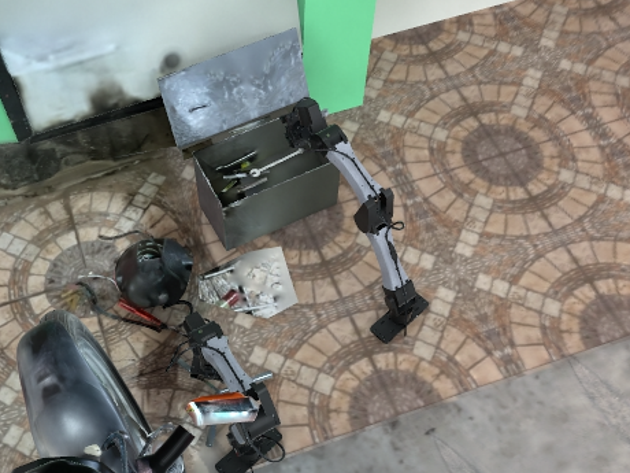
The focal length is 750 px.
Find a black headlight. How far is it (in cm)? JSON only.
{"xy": [159, 270], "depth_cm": 227.6}
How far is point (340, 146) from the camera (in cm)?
207.9
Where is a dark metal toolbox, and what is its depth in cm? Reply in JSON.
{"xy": [311, 187], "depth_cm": 242.1}
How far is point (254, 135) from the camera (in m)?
2.44
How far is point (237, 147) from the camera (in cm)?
244.7
